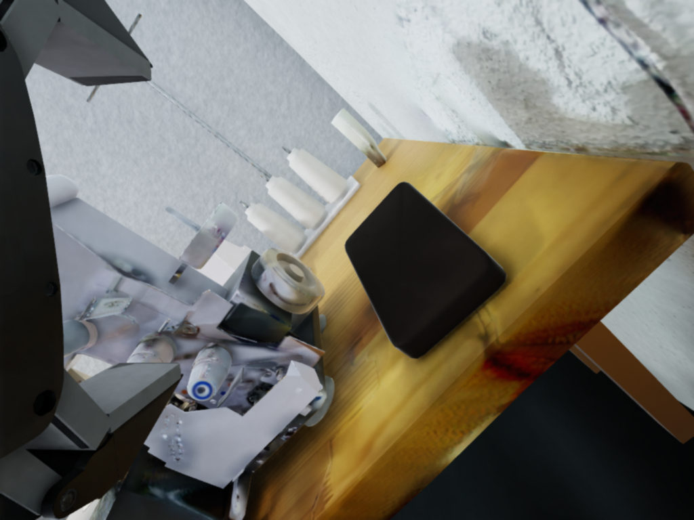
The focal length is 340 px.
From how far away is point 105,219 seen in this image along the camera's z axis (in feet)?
0.754

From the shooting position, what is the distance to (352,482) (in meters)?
0.204

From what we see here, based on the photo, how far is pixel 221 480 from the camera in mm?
254

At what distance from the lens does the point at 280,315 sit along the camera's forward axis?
9.63 inches

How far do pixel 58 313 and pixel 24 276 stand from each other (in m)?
0.010

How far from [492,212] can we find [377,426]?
17.0 cm

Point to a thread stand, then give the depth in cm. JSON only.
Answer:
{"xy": [334, 212], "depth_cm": 58.2}

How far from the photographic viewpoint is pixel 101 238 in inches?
8.39

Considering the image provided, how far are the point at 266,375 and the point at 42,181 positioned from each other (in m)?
0.211

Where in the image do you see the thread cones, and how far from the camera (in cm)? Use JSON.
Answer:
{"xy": [320, 176], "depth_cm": 56.5}

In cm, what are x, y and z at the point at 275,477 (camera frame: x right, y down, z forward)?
(-5.6, 17.1, 26.9)

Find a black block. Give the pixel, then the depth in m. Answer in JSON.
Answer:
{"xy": [448, 273], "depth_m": 0.210}

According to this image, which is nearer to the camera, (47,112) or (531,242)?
(531,242)

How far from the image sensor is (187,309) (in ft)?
0.733

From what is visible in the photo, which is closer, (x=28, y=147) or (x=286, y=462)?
(x=28, y=147)

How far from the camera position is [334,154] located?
0.700 meters

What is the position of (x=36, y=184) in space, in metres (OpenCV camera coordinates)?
(-0.061, -0.015, 0.067)

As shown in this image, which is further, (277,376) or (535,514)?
(535,514)

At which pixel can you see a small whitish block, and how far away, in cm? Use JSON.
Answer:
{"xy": [348, 127], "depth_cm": 51.3}

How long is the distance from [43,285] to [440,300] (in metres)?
0.181

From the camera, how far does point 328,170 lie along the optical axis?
0.572 meters
